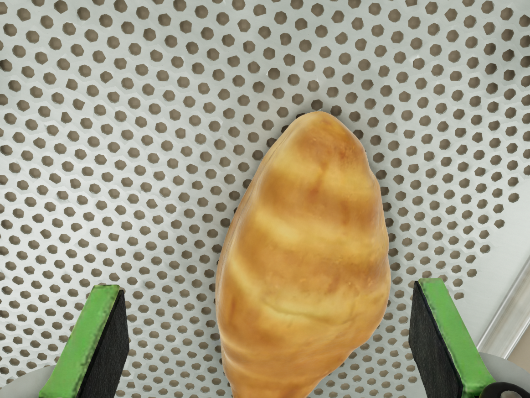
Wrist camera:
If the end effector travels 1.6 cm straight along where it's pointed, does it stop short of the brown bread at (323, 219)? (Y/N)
Y.
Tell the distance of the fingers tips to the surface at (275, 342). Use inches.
2.1 in in a straight line.
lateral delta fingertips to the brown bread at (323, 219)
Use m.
From here, 0.020 m to the right.
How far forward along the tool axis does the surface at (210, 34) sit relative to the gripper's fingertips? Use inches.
About 2.6 in, forward only.
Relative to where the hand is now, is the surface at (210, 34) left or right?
Left.
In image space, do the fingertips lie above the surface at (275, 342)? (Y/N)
Y.
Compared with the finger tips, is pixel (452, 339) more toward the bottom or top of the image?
Pixel (452, 339) is nearer the bottom of the image than the finger tips.
